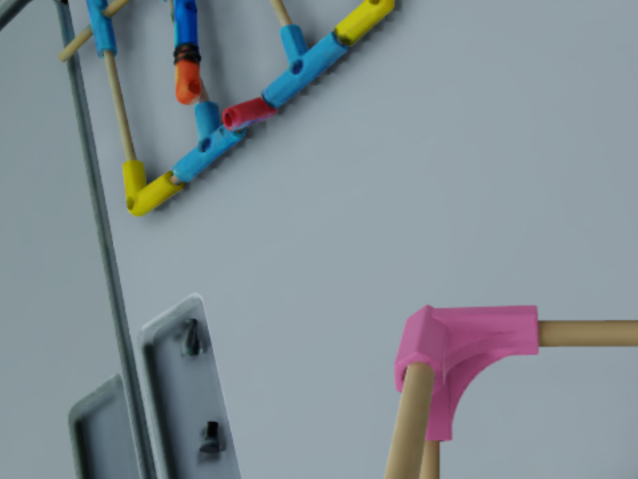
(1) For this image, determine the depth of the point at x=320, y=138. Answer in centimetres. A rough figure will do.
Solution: 45 cm.
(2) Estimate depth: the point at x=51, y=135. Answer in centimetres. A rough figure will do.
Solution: 58 cm.
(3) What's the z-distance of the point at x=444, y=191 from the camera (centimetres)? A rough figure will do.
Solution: 40 cm.
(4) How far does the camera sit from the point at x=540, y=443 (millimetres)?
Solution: 352 mm.
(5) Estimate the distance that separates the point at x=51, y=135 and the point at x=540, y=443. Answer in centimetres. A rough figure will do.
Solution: 33 cm.
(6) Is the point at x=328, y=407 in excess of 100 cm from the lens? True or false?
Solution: False.
